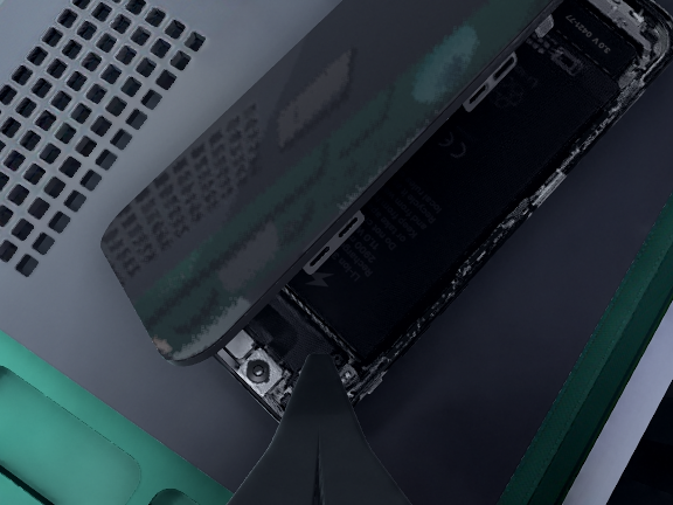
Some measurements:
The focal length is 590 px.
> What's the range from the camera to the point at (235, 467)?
Maybe 14.4 cm.
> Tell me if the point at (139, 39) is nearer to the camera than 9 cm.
no
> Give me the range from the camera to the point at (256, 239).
10.1 cm, roughly.
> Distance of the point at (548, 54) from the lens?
Roughly 16.0 cm.
